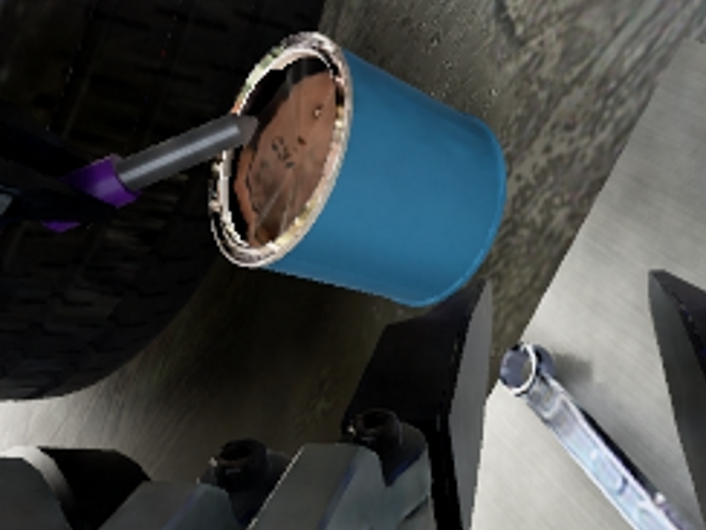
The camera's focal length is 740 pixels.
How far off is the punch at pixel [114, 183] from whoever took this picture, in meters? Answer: 0.297 meters
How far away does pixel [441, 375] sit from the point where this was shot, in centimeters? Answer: 9.2 centimeters
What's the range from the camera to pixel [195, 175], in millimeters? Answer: 454 millimeters
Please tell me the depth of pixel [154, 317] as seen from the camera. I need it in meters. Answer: 0.509 meters
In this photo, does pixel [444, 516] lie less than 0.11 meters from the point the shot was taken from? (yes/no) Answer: Yes
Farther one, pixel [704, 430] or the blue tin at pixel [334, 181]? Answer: The blue tin at pixel [334, 181]
